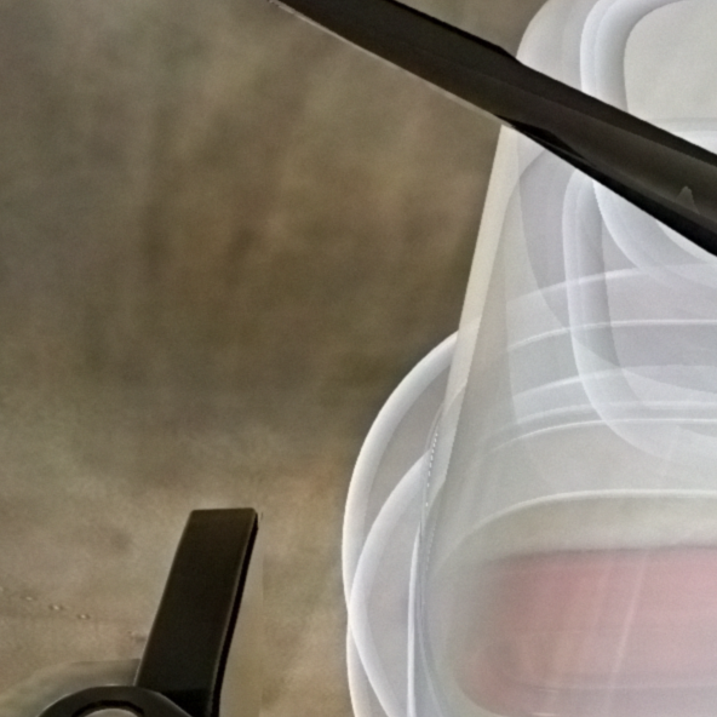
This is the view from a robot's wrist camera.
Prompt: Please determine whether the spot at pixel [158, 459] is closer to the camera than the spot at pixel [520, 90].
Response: nope

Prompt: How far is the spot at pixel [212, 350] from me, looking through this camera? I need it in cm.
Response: 18.5

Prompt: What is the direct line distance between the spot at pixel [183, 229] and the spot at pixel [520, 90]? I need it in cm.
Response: 10.1

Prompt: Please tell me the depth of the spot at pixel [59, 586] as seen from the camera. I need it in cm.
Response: 26.6

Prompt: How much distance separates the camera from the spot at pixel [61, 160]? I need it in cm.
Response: 15.1

